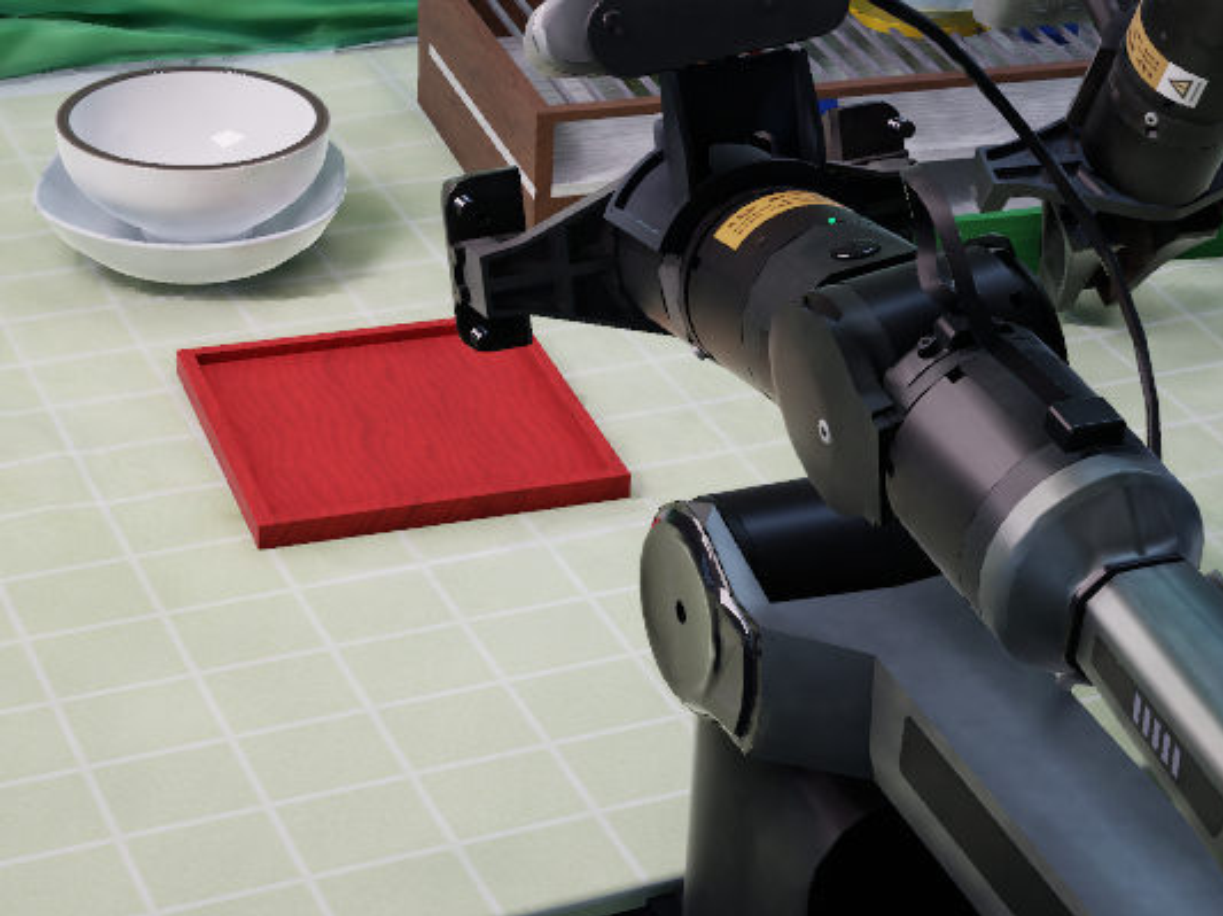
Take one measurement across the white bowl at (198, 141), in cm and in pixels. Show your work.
Physical size ≈ 10.8 cm
Edge pixels: (59, 154), (325, 154)
Size in pixels = 325 - 59 = 266 px
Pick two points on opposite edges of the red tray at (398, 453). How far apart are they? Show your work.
Physical size ≈ 14.2 cm
Edge pixels: (213, 451), (578, 399)
Size in pixels = √((578 - 213)² + (451 - 399)²) = 369 px
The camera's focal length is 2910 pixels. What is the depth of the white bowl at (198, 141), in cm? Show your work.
Distance from the camera = focal length · physical size / size in pixels = 2910 · 10.8 / 266 = 118.2 cm
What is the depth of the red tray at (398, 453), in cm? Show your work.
Distance from the camera = focal length · physical size / size in pixels = 2910 · 14.2 / 369 = 112.0 cm
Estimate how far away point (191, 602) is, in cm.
100.2
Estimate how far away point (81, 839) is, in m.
0.883
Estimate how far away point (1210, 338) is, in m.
1.227
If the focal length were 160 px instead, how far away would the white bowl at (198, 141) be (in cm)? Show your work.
Distance from the camera = focal length · physical size / size in pixels = 160 · 10.8 / 266 = 6.5 cm
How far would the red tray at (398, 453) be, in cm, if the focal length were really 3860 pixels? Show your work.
Distance from the camera = focal length · physical size / size in pixels = 3860 · 14.2 / 369 = 148.5 cm
